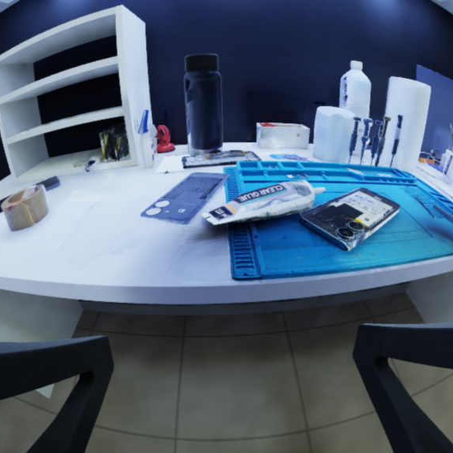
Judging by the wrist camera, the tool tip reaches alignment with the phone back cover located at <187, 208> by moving up.
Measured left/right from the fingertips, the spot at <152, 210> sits 101 millimetres left.
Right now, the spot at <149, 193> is 339 millimetres from the gripper tips.
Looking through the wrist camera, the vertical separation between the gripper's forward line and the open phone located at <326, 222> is 36 millimetres up.
